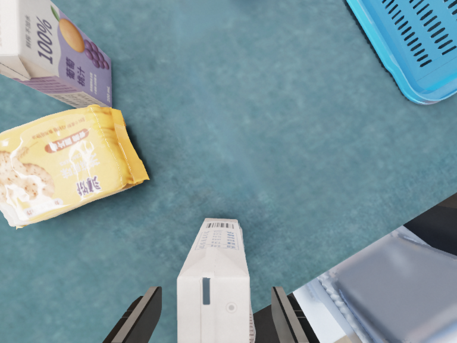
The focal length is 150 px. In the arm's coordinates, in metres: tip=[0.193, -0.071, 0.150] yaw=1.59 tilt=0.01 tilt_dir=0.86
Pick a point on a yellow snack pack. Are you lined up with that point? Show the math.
Yellow snack pack: at (52, 161)
Going straight down, the gripper lands at: (221, 243)
Error right in the image ≈ -0.159 m
Error up in the image ≈ 0.101 m
Image right, in the arm's axes = (cos(yaw), sin(yaw)) = (cos(1.59), sin(1.59)) = (-0.019, 1.000)
Image up, in the arm's axes = (-sin(yaw), cos(yaw)) = (-1.000, -0.019)
Move = error right × image right + error up × image up = -0.159 × (-0.019, 1.000) + 0.101 × (-1.000, -0.019) = (-0.098, -0.161) m
New position = tip + move = (0.193, -0.071) + (-0.098, -0.161) = (0.095, -0.232) m
Distance to move = √((-0.098)² + (-0.161)²) = 0.188 m
Lined up (within 0.02 m)? 0.188 ≥ 0.02, so no
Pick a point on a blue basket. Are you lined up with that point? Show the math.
Blue basket: at (412, 74)
Going straight down, the gripper lands at: (221, 243)
Error right in the image ≈ 0.243 m
Error up in the image ≈ 0.215 m
Image right, in the arm's axes = (cos(yaw), sin(yaw)) = (cos(1.59), sin(1.59)) = (-0.019, 1.000)
Image up, in the arm's axes = (-sin(yaw), cos(yaw)) = (-1.000, -0.019)
Move = error right × image right + error up × image up = 0.243 × (-0.019, 1.000) + 0.215 × (-1.000, -0.019) = (-0.220, 0.239) m
New position = tip + move = (0.193, -0.071) + (-0.220, 0.239) = (-0.027, 0.168) m
Distance to move = √((-0.220)² + 0.239²) = 0.325 m
Lined up (within 0.02 m)? 0.325 ≥ 0.02, so no
